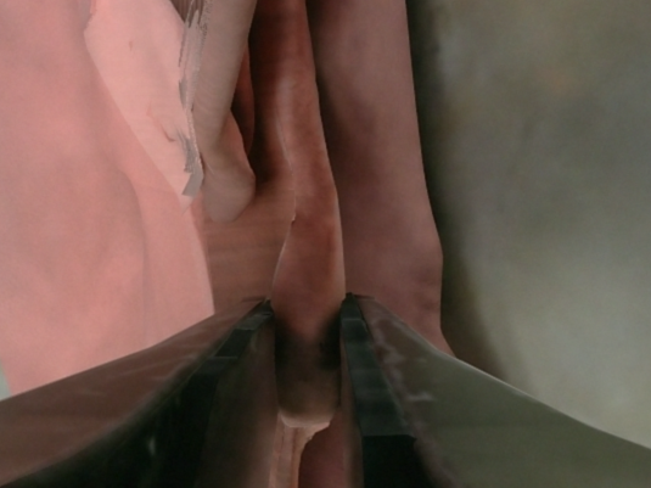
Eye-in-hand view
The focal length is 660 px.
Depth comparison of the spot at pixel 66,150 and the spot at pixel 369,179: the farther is the spot at pixel 66,150.
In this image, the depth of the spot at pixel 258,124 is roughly 11.5 centimeters.
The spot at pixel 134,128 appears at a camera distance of 12.8 centimeters.
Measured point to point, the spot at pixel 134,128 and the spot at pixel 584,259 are 8.8 centimeters apart.
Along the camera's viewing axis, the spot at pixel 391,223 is 12.3 centimeters out.
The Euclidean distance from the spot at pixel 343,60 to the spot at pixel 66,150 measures 7.5 centimeters.
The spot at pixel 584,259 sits 11.9 centimeters from the camera.
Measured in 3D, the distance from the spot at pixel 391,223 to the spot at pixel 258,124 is 3.0 centimeters.
